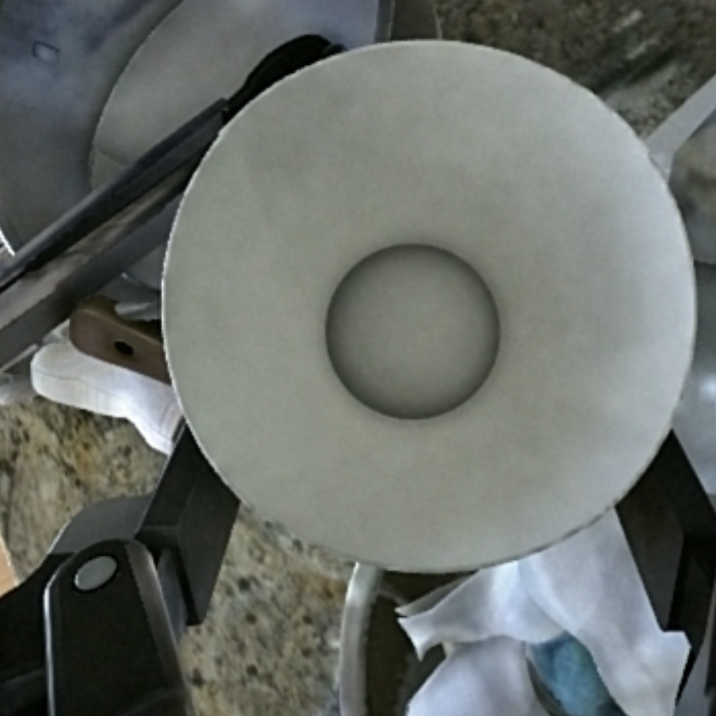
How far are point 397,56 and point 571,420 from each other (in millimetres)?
78

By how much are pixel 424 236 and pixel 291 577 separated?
227 millimetres

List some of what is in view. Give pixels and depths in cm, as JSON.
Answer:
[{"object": "white cup", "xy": [457, 371], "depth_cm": 19.2}]

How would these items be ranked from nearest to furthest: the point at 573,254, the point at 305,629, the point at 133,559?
the point at 133,559 → the point at 573,254 → the point at 305,629

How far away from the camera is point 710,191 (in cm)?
14.8

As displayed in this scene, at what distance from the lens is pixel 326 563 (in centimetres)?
33.1

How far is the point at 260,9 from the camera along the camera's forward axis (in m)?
0.261

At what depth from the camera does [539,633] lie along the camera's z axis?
0.647 feet

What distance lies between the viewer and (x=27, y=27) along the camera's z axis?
0.237 m

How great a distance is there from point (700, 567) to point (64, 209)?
0.860ft

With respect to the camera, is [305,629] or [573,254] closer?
[573,254]

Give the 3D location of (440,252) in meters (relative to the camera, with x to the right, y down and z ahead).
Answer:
(0.031, -0.040, 0.192)

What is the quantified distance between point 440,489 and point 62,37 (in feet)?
0.860

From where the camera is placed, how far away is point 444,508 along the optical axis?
0.111 metres

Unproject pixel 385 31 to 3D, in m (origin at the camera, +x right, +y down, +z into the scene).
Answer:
(0.009, -0.091, 0.142)

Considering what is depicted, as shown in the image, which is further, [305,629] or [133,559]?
[305,629]

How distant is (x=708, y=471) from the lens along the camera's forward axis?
6.74 inches

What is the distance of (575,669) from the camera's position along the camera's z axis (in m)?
0.199
